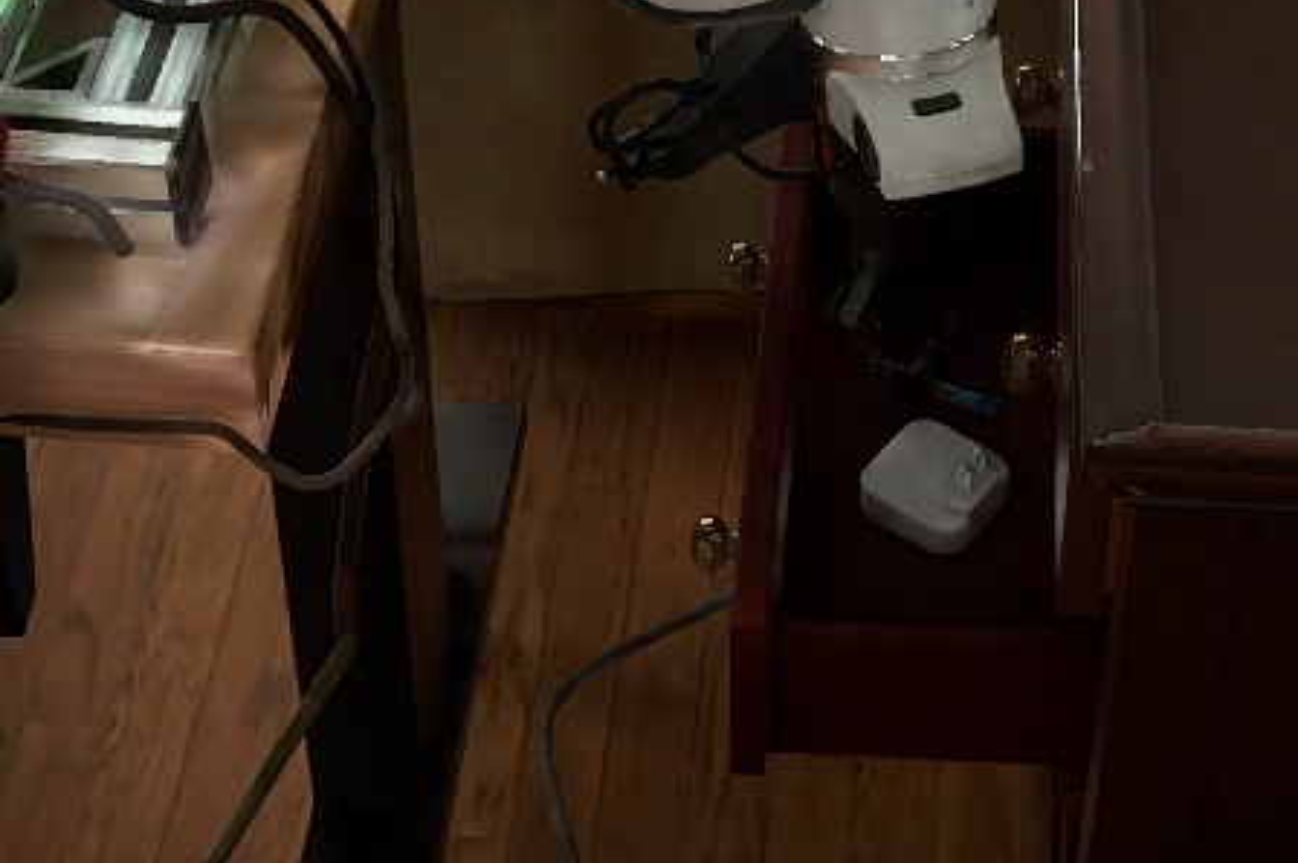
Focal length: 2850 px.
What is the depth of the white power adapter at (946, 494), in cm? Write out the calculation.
Actual size ≈ 6.2 cm
Edge pixels: (878, 456), (990, 518)
Apparent size = √((990 - 878)² + (518 - 456)²) = 128 px
Depth = focal length × actual size / apparent size = 2850 × 6.2 / 128 = 138.0 cm
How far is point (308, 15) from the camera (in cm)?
113.9
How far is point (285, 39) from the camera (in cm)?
112.7
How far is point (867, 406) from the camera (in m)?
1.423
